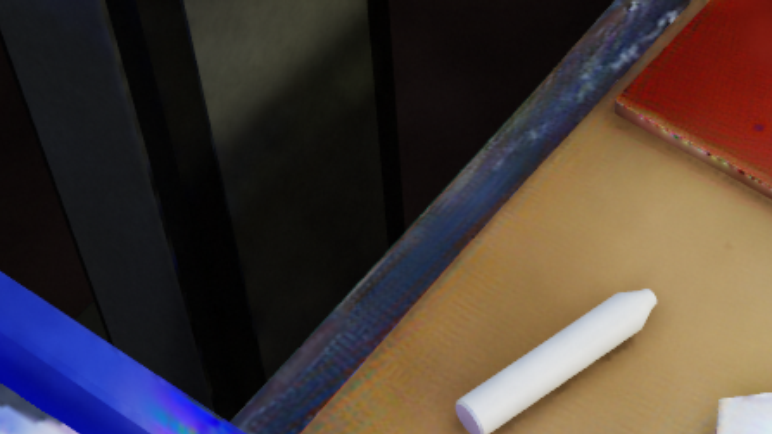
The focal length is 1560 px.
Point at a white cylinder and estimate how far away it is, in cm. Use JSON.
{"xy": [489, 398], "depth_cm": 50.3}
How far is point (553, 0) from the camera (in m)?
1.70
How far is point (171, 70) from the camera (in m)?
0.59
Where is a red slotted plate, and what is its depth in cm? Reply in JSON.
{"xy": [700, 90], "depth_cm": 58.8}
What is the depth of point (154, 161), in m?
0.64
